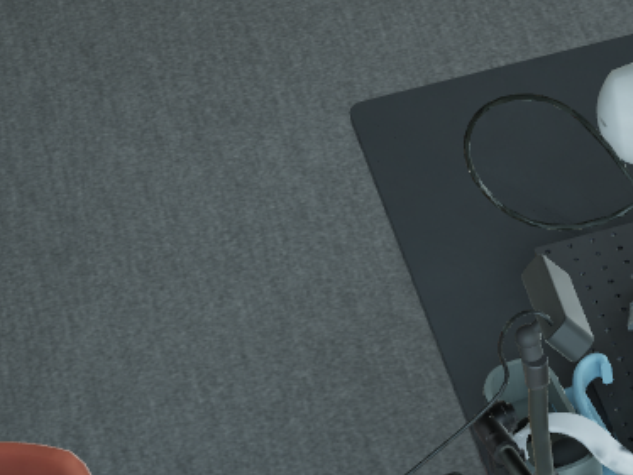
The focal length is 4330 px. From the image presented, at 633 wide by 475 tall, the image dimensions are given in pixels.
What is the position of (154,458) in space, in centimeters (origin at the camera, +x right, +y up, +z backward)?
(-21.7, -29.7, -579.5)

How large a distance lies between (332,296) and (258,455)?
1.103 ft

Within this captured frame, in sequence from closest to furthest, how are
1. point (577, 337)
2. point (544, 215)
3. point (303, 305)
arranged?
point (577, 337) < point (544, 215) < point (303, 305)

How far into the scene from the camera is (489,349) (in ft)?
15.419

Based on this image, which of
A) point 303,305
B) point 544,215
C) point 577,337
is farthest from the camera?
point 303,305

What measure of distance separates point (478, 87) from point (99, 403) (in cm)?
105.3

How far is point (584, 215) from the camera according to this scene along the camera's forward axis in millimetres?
4851

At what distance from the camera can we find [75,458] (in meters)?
4.900

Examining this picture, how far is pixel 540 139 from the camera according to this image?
4968mm

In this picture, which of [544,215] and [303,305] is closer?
[544,215]

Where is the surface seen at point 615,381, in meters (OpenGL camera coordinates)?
(0.319, -0.153, -4.611)

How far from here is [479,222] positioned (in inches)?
191.70

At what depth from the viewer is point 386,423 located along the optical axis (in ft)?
18.980

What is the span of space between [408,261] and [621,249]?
0.241 metres

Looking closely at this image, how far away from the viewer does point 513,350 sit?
4692mm

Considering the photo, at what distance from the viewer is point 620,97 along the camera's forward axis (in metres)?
4.289

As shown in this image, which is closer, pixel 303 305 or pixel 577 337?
pixel 577 337

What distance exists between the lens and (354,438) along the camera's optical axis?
5770 mm

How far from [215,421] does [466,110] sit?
95.2cm

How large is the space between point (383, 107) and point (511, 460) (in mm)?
950

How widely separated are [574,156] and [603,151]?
0.033 meters

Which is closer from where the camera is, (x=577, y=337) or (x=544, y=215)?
(x=577, y=337)

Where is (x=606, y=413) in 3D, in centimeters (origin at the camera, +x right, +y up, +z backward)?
(30.7, -18.6, -457.4)
